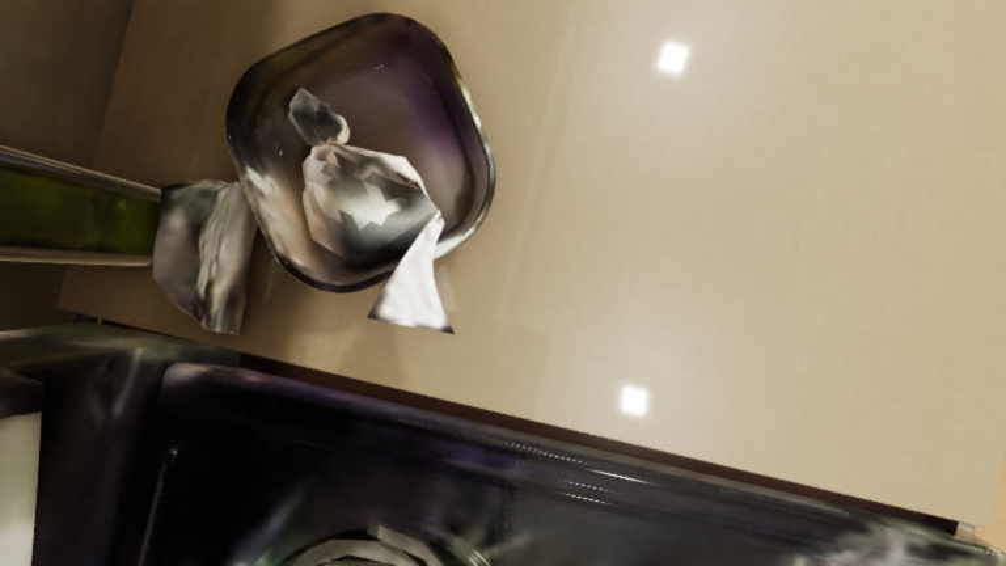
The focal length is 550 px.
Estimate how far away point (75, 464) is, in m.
0.302
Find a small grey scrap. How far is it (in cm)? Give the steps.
Location: (312, 119)
Endpoints: (302, 136), (331, 107)
Size in pixels = √((331 - 302)² + (136 - 107)²) = 41 px
Physical size ≈ 2.3 cm
Distance from the camera = focal length · physical size / size in pixels = 550 · 2.3 / 41 = 30.9 cm
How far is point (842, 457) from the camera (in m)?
0.372
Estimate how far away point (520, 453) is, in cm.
36.2
